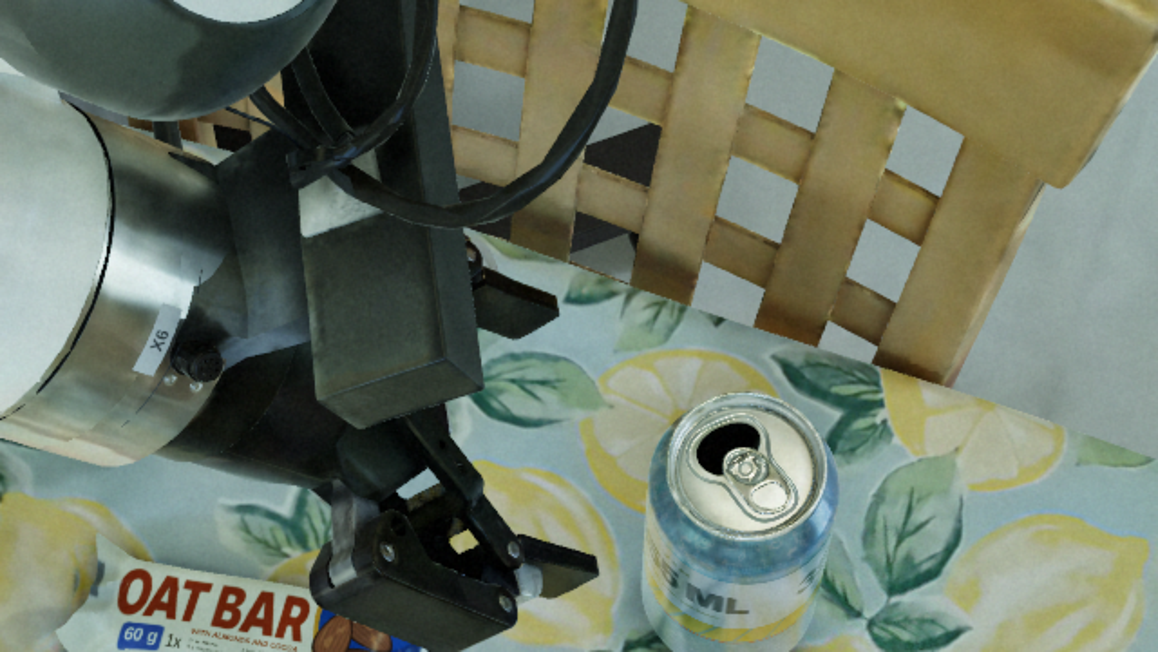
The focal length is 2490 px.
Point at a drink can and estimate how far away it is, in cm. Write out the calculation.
Location: (731, 486)
Edges: (646, 517), (834, 528)
Span in pixels = sqrt((834 - 646)**2 + (528 - 517)**2) = 188 px
Real span ~ 6.4 cm
Distance = focal length * real span / span in pixels = 2490 * 6.4 / 188 = 84.8 cm
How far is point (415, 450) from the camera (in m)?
0.719
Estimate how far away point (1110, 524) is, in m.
0.951
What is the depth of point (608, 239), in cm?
178.6
